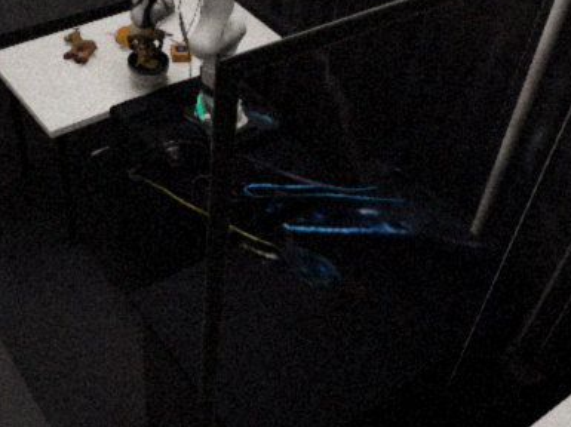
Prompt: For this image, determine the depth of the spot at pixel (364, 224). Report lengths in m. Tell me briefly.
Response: 2.83 metres from the camera.

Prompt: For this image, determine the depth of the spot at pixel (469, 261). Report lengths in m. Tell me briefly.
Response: 2.76 metres from the camera.

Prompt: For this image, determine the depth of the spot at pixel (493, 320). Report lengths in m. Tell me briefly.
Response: 2.58 metres from the camera.

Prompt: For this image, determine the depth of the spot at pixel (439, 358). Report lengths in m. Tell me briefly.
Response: 2.45 metres from the camera.

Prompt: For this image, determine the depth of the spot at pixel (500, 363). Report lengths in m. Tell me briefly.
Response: 3.33 metres from the camera.

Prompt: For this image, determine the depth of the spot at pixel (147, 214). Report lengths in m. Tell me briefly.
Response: 3.14 metres from the camera.

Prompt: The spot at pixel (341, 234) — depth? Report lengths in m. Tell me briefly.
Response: Estimated at 2.78 metres.

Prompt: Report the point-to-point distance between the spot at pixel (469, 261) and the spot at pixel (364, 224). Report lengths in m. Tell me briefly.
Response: 0.39 metres or so.

